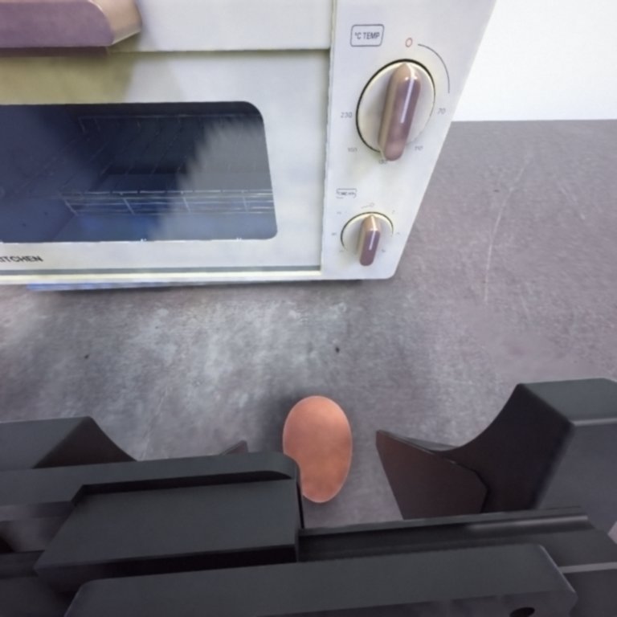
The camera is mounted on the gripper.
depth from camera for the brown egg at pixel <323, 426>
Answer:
5.7 in
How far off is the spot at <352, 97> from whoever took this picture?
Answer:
4.9 in
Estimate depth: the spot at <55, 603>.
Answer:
1.2 in
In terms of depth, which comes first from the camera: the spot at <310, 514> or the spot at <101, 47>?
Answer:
the spot at <101, 47>
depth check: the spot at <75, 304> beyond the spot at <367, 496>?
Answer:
yes
